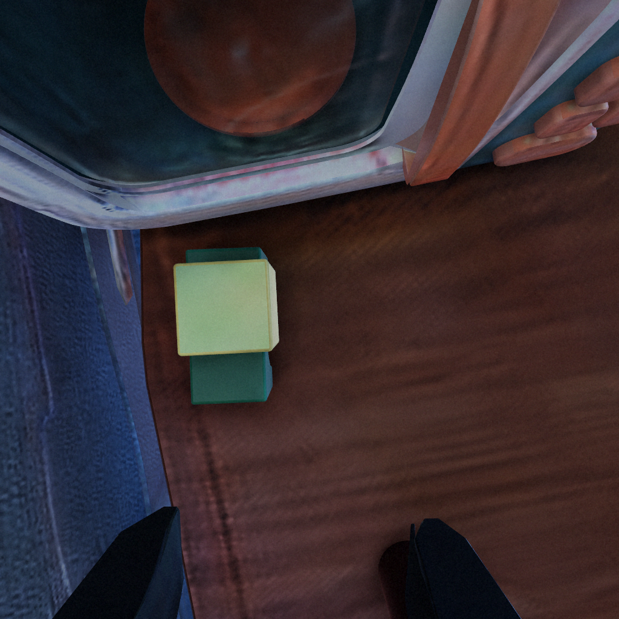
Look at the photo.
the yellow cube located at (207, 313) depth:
12.0 centimeters
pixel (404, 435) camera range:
18.1 centimeters
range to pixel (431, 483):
18.1 centimeters
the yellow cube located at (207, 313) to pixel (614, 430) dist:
19.5 centimeters
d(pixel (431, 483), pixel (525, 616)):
7.7 centimeters
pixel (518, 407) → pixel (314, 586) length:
12.7 centimeters
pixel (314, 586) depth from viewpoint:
18.0 centimeters
